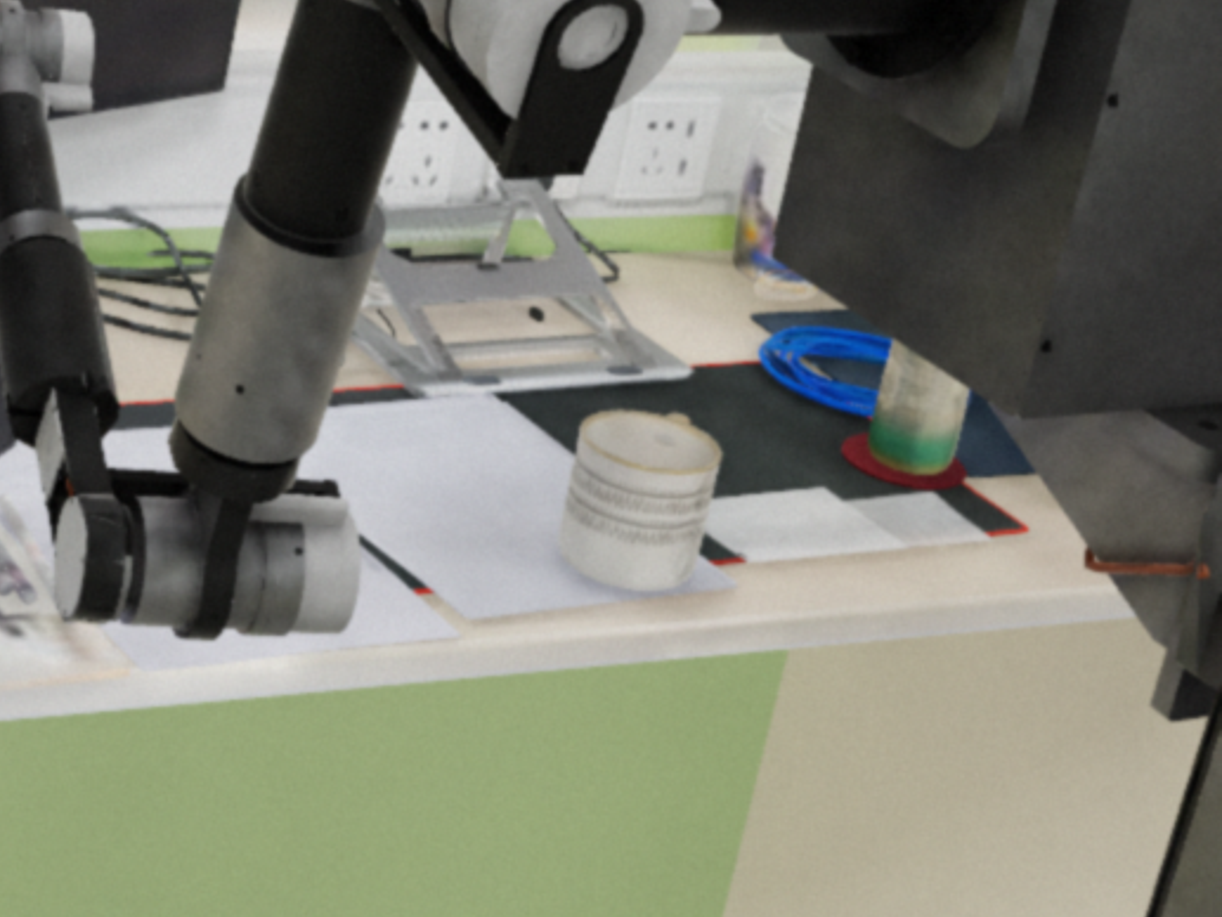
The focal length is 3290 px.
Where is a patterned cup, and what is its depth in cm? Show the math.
Position in the image: (637, 528)
Endpoints: (569, 483), (708, 513)
Apparent size = √((708 − 569)² + (513 − 483)²) = 142 px
True size ≈ 8.5 cm
Depth = focal length × true size ÷ apparent size = 3290 × 8.5 ÷ 142 = 196.9 cm
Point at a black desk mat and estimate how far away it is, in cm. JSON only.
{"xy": [750, 433], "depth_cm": 224.9}
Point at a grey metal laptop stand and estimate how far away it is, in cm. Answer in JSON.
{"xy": [450, 282], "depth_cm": 230.9}
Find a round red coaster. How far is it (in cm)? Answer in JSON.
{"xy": [953, 476], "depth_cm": 223.1}
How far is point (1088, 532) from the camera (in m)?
1.459
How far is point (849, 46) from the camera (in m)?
1.356
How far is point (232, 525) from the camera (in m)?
1.477
